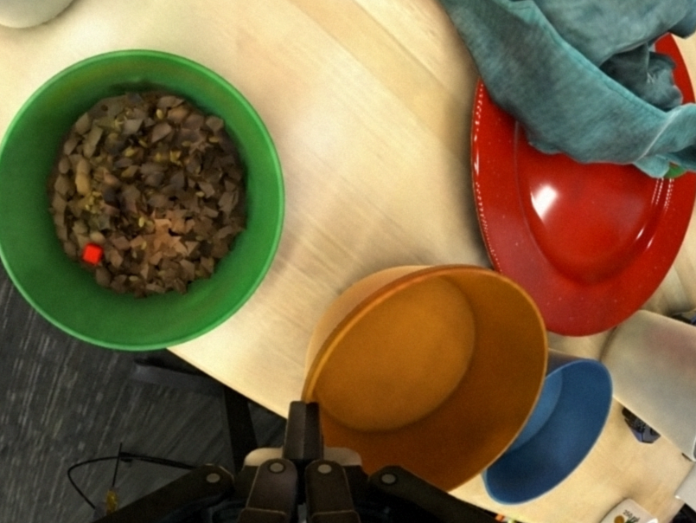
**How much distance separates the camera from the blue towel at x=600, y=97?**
18.0 centimetres

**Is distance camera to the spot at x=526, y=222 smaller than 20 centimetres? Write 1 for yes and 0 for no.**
0

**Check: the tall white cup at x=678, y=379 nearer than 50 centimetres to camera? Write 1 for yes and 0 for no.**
1

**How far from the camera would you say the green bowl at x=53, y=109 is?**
14.4 centimetres

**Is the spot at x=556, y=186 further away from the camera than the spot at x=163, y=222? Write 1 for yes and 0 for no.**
1

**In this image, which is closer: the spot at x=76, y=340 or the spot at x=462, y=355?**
the spot at x=462, y=355

